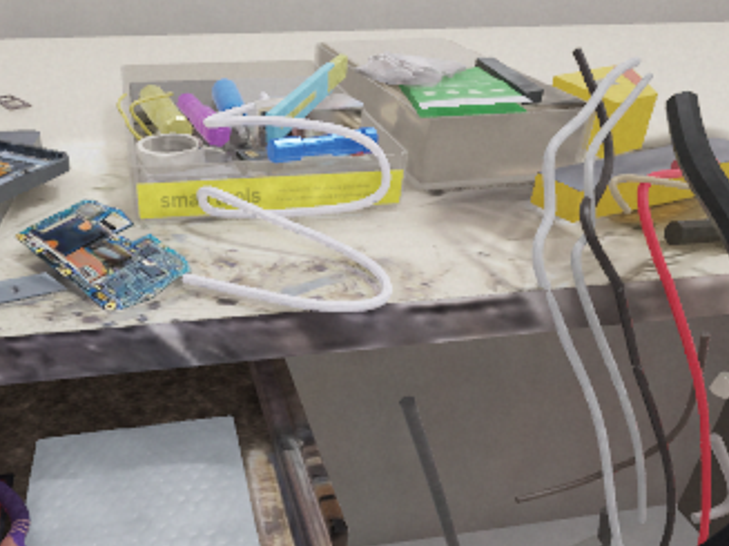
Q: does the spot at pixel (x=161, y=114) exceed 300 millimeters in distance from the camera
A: Yes
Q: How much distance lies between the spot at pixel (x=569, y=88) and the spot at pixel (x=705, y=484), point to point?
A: Just about 263 millimeters.
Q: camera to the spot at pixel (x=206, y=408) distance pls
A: Estimated at 373 millimeters.
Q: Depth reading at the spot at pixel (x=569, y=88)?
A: Looks like 520 millimeters.
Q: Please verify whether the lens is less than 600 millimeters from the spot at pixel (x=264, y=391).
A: Yes
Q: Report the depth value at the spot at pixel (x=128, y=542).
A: That's 279 millimeters.
